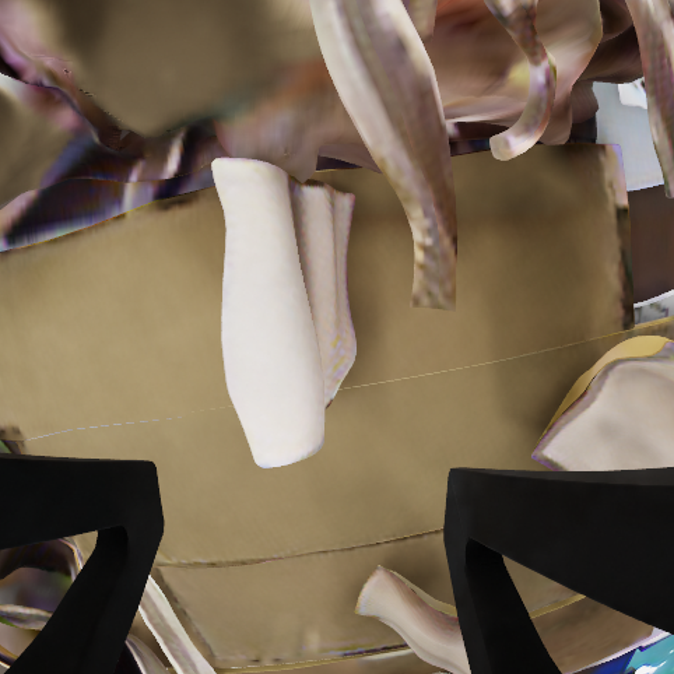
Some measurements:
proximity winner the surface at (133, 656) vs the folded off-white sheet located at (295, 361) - The folded off-white sheet located at (295, 361).
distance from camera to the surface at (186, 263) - 21 cm.
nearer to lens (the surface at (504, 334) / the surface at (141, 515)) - The surface at (141, 515).
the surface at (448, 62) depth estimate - 12 cm.
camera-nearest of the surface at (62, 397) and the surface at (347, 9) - The surface at (347, 9).
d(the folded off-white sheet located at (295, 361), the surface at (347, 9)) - 10 cm.
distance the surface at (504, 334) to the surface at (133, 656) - 34 cm.
